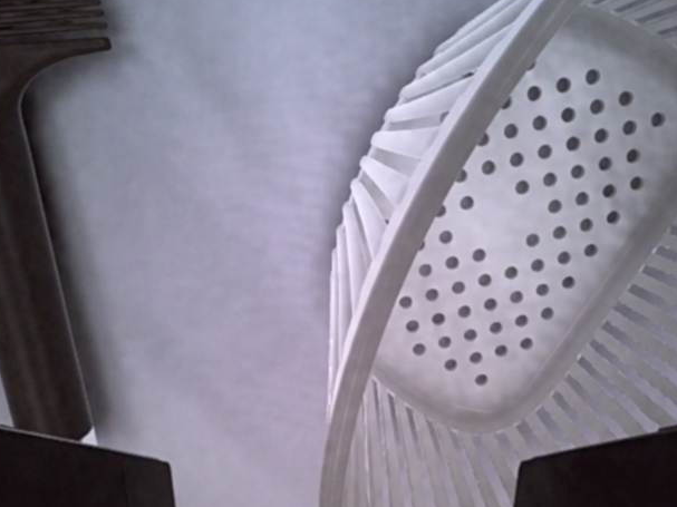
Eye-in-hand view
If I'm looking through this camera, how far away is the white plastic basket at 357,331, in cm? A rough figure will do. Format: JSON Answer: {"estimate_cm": 6}
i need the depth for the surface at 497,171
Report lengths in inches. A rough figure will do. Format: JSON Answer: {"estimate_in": 6}
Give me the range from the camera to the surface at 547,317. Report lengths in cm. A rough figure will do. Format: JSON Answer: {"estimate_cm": 16}
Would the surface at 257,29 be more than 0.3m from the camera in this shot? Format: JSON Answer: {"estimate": false}
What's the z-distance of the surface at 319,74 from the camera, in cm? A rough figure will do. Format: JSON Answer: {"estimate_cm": 14}
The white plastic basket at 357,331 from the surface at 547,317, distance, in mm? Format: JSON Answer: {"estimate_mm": 122}
